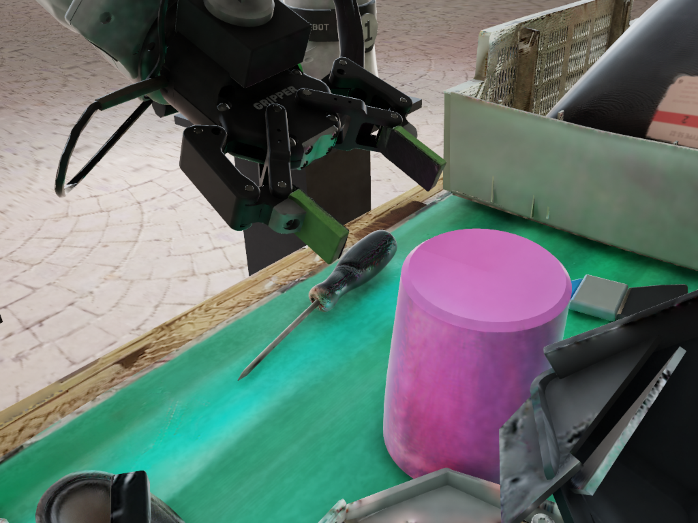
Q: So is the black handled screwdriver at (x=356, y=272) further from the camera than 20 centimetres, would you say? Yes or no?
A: Yes
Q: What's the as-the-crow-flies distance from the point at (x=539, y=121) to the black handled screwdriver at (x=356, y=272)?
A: 22 centimetres
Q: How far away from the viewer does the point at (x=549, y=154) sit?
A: 64 centimetres
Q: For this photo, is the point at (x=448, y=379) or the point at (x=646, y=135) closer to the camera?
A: The point at (x=448, y=379)
